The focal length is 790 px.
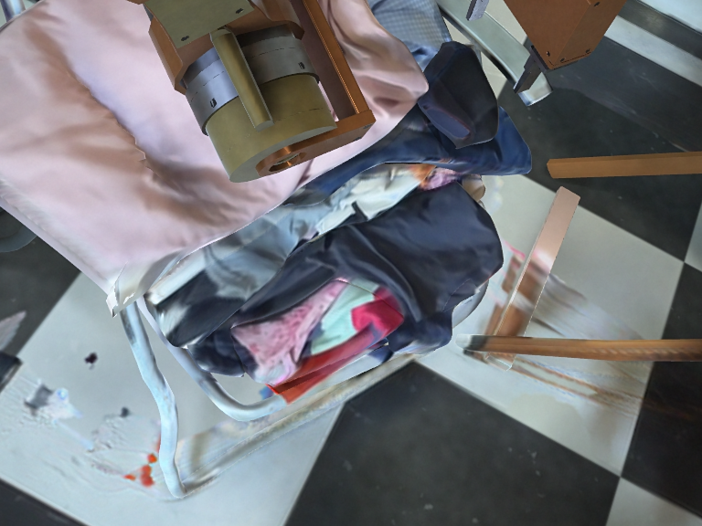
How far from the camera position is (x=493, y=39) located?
0.900 meters

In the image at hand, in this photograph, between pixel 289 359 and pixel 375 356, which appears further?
pixel 375 356

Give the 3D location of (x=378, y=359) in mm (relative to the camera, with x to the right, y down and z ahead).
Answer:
(31, 108, 883)

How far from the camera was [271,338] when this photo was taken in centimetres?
81.7

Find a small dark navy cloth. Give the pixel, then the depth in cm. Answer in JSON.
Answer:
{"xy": [473, 121], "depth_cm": 80.4}

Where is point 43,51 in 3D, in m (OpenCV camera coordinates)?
(-0.274, -0.189, 0.700)

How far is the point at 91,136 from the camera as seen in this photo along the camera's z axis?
2.205ft

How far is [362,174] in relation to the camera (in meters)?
0.847

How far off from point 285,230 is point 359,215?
0.331ft

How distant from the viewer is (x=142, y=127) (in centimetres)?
69.2

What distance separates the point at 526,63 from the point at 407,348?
1.106 feet

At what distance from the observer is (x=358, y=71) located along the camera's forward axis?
72.8cm

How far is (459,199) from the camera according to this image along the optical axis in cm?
93.3

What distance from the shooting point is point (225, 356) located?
80.3cm

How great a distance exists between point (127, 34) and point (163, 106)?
0.075m

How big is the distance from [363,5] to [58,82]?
0.296 metres

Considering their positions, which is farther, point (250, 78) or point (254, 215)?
point (254, 215)

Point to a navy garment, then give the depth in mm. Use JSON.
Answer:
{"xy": [415, 277], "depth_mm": 870}
